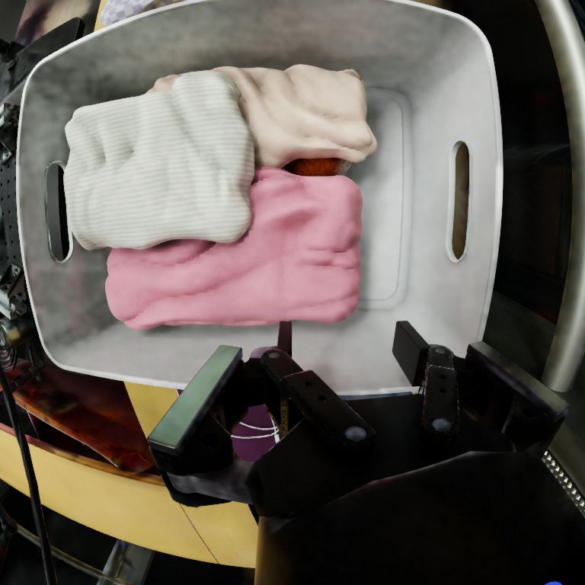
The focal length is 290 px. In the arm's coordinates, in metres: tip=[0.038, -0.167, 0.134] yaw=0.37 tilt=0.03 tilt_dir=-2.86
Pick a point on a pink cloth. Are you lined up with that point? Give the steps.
Pink cloth: pixel (312, 231)
Where the gripper would land: (331, 294)
Offset right in the image ≈ -0.017 m
Offset up in the image ≈ 0.052 m
Image right, in the arm's axes = (cos(yaw), sin(yaw)) = (cos(0.37), sin(0.37)) = (0.932, 0.362)
Image up, in the arm's axes = (-sin(yaw), cos(yaw)) = (-0.362, 0.932)
Move = offset right × image right + offset up × image up = -0.017 × (0.932, 0.362) + 0.052 × (-0.362, 0.932) = (-0.035, 0.042) m
Goal = tip + move = (0.038, -0.167) + (-0.035, 0.042) = (0.003, -0.125) m
Distance to move = √((-0.035)² + 0.042²) = 0.055 m
Lined up (within 0.02 m)? 0.055 ≥ 0.02, so no
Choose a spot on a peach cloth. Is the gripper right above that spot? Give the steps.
Peach cloth: pixel (282, 115)
Where the gripper would land: (331, 294)
Offset right in the image ≈ -0.042 m
Offset up in the image ≈ 0.151 m
Image right, in the arm's axes = (cos(yaw), sin(yaw)) = (cos(0.37), sin(0.37)) = (0.932, 0.362)
Image up, in the arm's axes = (-sin(yaw), cos(yaw)) = (-0.362, 0.932)
Move = offset right × image right + offset up × image up = -0.042 × (0.932, 0.362) + 0.151 × (-0.362, 0.932) = (-0.094, 0.126) m
Goal = tip + move = (0.038, -0.167) + (-0.094, 0.126) = (-0.056, -0.041) m
Distance to move = √((-0.094)² + 0.126²) = 0.157 m
Lined up (within 0.02 m)? 0.157 ≥ 0.02, so no
